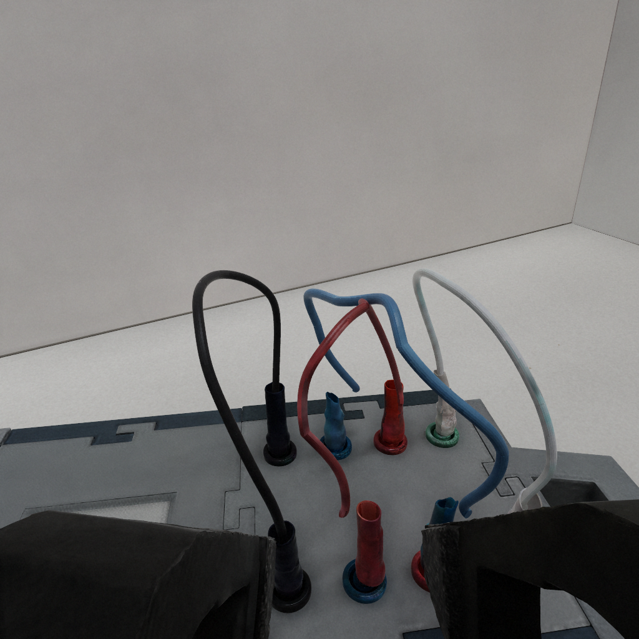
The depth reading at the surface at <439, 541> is 9 centimetres.
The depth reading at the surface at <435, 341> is 18 centimetres.
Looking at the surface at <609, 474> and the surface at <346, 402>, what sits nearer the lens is the surface at <609, 474>.
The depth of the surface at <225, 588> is 7 centimetres.
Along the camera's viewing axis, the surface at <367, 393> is 36 centimetres out.
